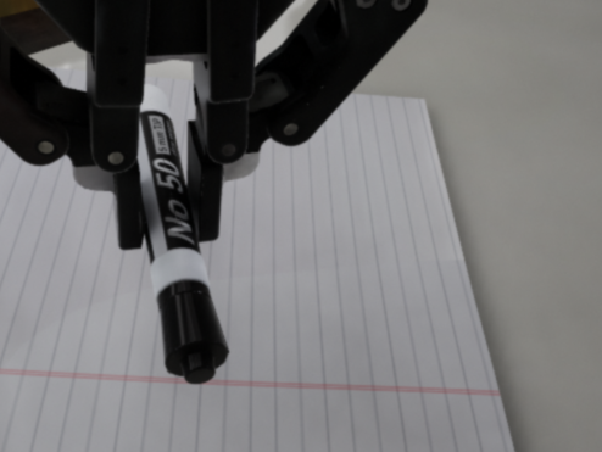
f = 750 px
[request] the spot at column 278, row 385 or the spot at column 574, row 90 nearer to camera
[reply] spot at column 278, row 385
[request] I need to know which is nearer the camera, the spot at column 594, row 116 or the spot at column 138, row 42.
[reply] spot at column 138, row 42
[request] From where this photo was taken, how far away is the spot at column 542, row 206? (Unit: millimeters) Digits only.
[reply] 363
